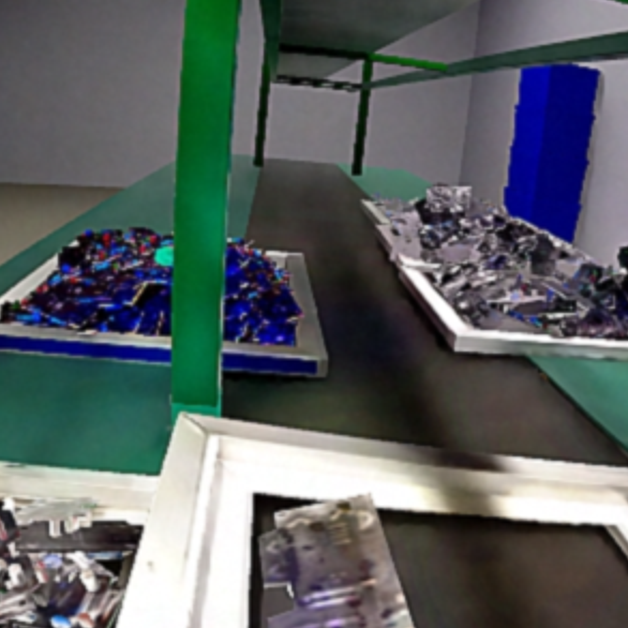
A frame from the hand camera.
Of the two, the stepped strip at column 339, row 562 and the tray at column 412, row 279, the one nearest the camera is the stepped strip.
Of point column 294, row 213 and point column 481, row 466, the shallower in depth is point column 481, row 466.
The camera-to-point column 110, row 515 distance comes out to 0.403 metres.
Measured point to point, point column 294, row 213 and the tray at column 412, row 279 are 0.718 metres apart.
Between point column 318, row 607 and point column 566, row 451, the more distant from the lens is point column 566, row 451.
